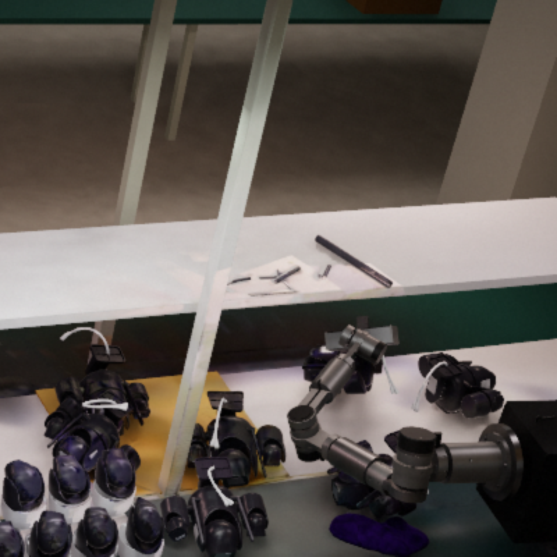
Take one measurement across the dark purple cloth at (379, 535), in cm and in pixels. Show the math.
Real size ≈ 22.3 cm
Endpoints: (330, 531), (428, 539)
Apparent size = √((428 − 330)² + (539 − 531)²) = 98 px
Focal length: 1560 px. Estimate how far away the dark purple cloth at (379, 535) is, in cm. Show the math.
Depth = focal length × real size / apparent size = 1560 × 22.3 / 98 = 355.0 cm
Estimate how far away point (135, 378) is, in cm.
386.7
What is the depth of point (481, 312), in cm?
444.2
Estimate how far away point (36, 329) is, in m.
3.987
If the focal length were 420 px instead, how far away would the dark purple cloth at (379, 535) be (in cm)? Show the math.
Depth = focal length × real size / apparent size = 420 × 22.3 / 98 = 95.6 cm
